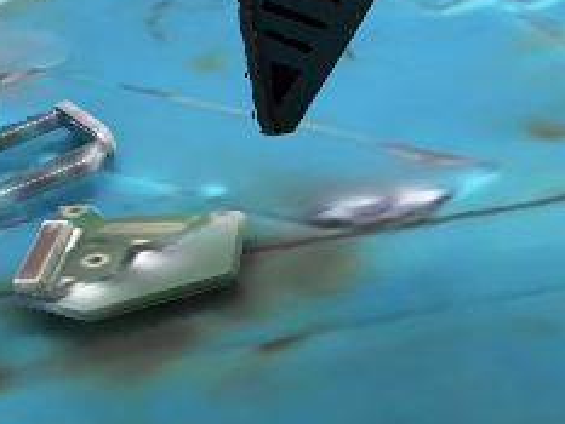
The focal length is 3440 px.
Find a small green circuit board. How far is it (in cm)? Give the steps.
Position in the image: (59, 265)
Opposite edges: (21, 261), (237, 269)
Size in pixels = √((237 − 21)² + (269 − 261)²) = 216 px
Physical size ≈ 2.1 cm
Depth = focal length × physical size ÷ size in pixels = 3440 × 2.1 ÷ 216 = 33.4 cm
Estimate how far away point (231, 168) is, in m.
0.355
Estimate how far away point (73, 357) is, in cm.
32.3
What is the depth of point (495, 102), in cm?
36.2
